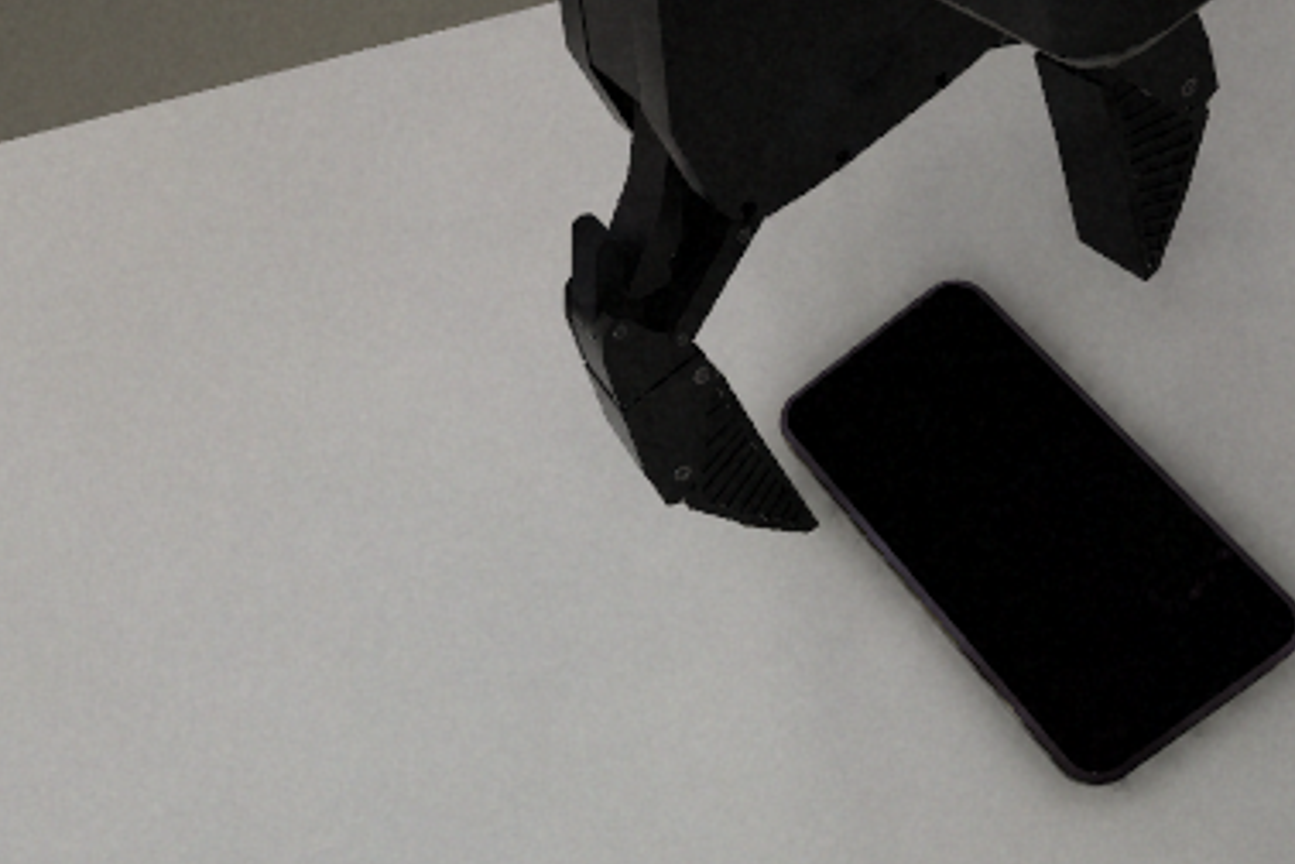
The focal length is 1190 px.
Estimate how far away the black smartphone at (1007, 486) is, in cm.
35.4
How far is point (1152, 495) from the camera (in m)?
0.34
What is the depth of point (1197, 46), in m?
0.28
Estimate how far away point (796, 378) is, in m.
0.40
